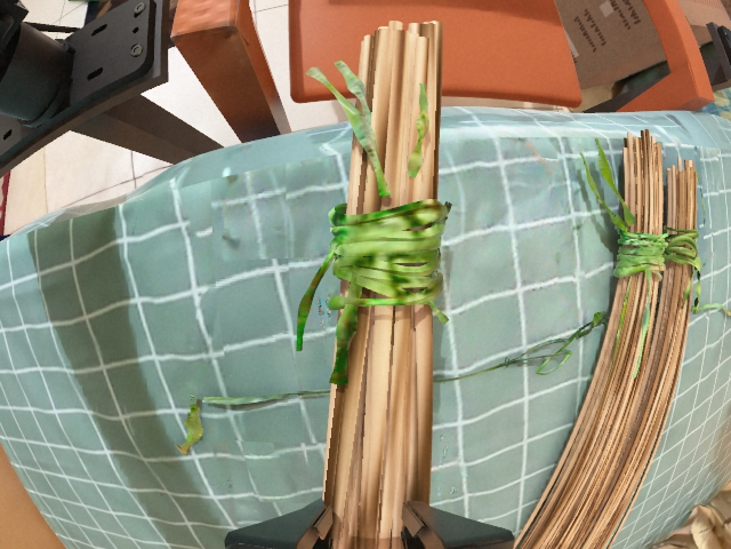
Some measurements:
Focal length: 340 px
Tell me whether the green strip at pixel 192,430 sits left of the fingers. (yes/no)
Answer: yes
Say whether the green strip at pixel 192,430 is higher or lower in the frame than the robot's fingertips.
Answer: higher
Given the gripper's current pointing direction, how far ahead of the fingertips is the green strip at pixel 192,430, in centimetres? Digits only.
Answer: 5.4
